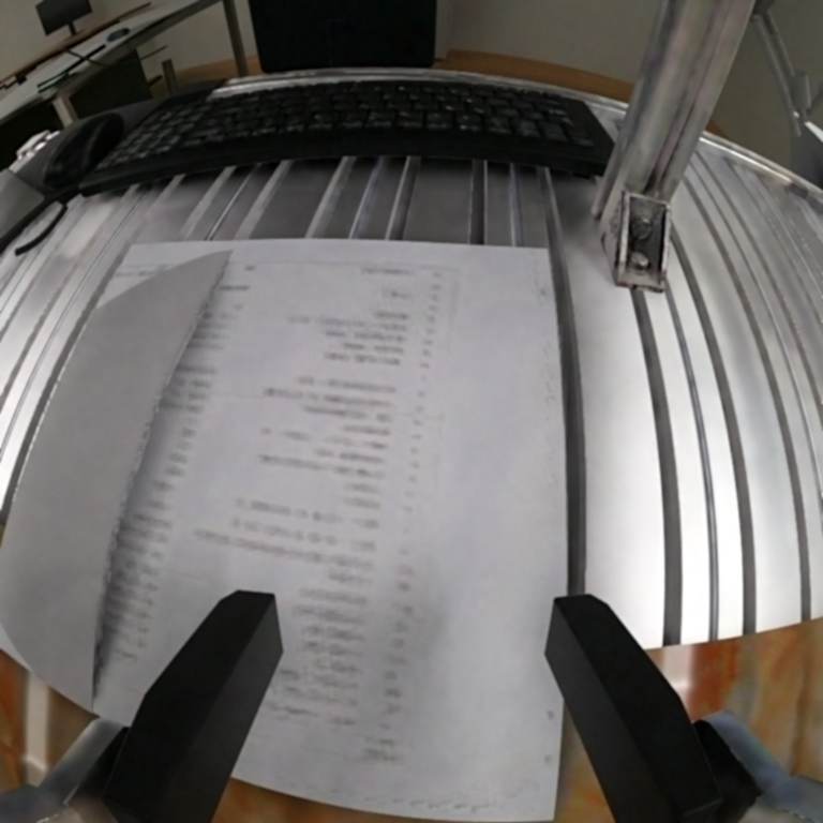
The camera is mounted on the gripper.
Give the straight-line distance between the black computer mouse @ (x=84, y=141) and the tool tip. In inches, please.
Around 16.2 inches.
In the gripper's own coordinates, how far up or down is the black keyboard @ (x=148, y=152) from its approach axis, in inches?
Up by 8.1 inches.
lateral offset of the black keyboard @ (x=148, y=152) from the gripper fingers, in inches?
Left by 7.1 inches.
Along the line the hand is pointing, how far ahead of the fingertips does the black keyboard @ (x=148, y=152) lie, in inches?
Around 6.0 inches.
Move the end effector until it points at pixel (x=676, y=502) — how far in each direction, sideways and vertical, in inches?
Right by 4.0 inches, up by 0.2 inches.
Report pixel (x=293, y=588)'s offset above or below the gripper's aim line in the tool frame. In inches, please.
Down by 0.5 inches.
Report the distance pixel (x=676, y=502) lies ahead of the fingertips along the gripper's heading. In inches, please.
Around 2.3 inches.
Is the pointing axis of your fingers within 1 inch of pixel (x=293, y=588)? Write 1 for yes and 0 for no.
0
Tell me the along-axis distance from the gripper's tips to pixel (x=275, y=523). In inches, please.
Around 1.9 inches.
